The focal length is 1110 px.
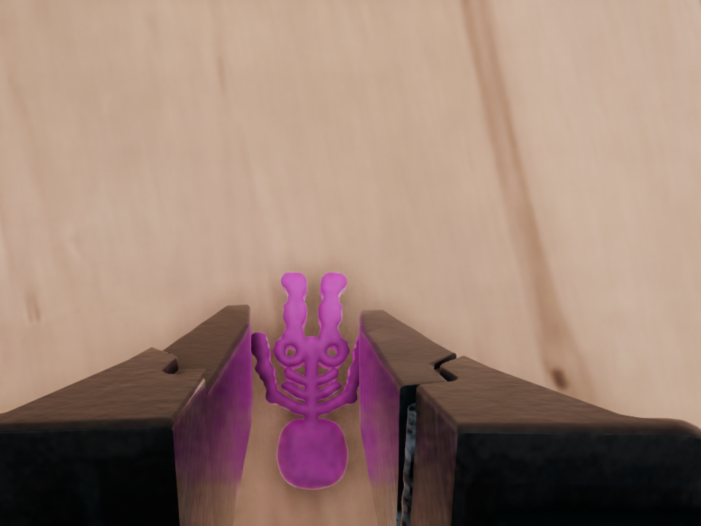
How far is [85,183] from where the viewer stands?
206mm

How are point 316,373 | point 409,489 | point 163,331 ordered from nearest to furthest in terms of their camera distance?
point 409,489, point 316,373, point 163,331

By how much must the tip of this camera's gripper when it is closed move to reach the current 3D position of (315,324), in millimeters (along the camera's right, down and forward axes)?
(0, -1, 20)

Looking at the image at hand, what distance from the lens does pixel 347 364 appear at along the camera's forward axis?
20.8 cm

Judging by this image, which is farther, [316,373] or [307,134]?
[307,134]

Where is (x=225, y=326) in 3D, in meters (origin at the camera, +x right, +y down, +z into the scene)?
(-0.019, 0.010, 0.168)

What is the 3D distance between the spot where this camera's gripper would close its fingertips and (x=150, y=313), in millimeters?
35

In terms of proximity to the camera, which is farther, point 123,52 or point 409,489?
point 123,52

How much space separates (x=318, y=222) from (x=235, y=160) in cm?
2.0

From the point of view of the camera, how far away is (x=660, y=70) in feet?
0.726

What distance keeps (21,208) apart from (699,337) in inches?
5.15

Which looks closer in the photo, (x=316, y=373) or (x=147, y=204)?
(x=316, y=373)

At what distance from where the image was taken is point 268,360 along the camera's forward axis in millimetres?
181

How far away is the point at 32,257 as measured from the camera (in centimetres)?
20.3

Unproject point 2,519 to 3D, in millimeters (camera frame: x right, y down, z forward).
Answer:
(-37, 27, 118)

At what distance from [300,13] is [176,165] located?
0.124 ft

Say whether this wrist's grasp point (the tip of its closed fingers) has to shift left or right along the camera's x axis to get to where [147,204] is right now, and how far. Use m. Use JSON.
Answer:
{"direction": "left", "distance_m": 0.031}

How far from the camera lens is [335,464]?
17.8 centimetres

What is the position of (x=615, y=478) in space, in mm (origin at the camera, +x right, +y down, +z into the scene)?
(28, 23, 118)

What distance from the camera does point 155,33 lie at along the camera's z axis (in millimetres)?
210

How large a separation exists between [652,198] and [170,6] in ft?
0.328

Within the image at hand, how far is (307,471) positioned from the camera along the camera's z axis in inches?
7.00

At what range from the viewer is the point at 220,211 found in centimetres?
20.8

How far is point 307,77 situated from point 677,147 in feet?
0.242

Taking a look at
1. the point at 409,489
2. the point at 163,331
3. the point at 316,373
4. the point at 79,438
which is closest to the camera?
the point at 79,438

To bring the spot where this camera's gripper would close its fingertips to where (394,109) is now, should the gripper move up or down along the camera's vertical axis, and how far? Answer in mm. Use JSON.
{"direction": "up", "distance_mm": 42}

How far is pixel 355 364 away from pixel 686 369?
2.86 inches
